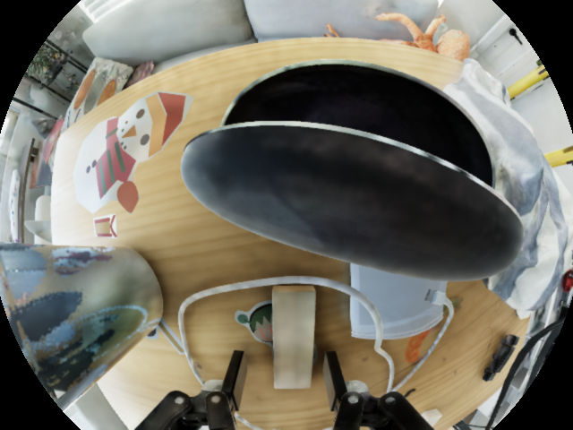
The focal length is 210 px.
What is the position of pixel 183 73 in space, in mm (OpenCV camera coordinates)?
(-89, -121, 132)

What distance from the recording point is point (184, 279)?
0.121 meters

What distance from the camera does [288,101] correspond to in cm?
9.9

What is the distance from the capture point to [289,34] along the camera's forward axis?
2.182 ft

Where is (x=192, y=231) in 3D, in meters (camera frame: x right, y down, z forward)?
(-0.061, 0.011, 0.123)

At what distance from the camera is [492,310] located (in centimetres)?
11.9

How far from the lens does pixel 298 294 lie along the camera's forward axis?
0.355 ft

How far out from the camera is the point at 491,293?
0.120 m

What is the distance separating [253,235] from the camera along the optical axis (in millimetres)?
123

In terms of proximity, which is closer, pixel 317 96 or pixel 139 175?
pixel 317 96

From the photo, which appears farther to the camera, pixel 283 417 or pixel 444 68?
pixel 444 68

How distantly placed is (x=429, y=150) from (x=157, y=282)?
0.190m

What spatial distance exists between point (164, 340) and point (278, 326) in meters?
0.096

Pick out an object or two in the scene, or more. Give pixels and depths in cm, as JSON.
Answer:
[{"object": "rectangular block", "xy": [291, 370], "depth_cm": 10.5}, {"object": "black oval case", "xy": [380, 150], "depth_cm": 3.3}, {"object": "white charging cable", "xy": [368, 305], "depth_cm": 7.6}]

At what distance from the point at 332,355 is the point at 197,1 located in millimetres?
1064

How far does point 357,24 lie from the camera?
22.43 inches

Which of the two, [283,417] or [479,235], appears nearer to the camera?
[479,235]

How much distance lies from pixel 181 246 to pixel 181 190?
0.124ft
